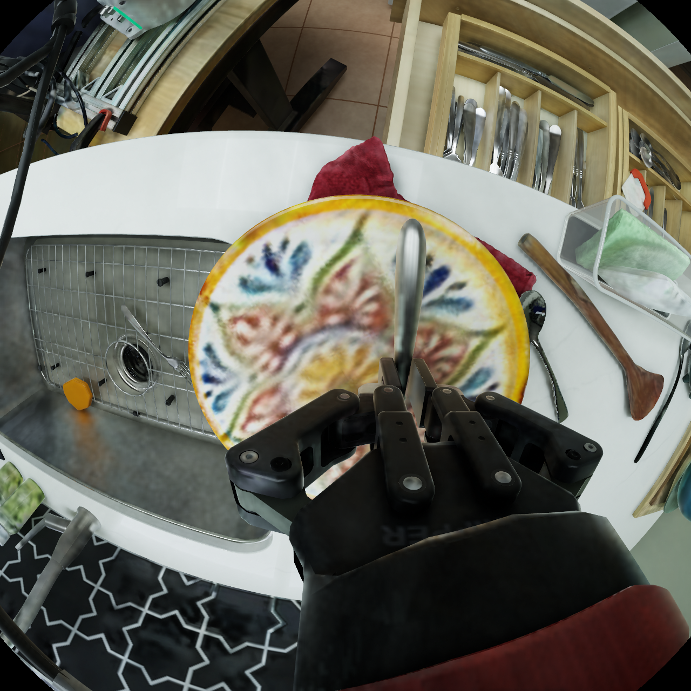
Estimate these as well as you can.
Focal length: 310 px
(1) delta depth the brown wooden spoon at (638, 380) vs the silver cutlery handle at (406, 304) (inches)?
Solution: About 3.7 inches.
(2) Distance of the spot at (38, 424) from the lens (inches)?
Solution: About 17.5 inches.
(3) What's the distance to the sink rack at (164, 281) from the camera position (inches)?
Solution: About 18.1 inches.
(4) Depth reading at the spot at (264, 173) (inches)?
Solution: About 8.0 inches.
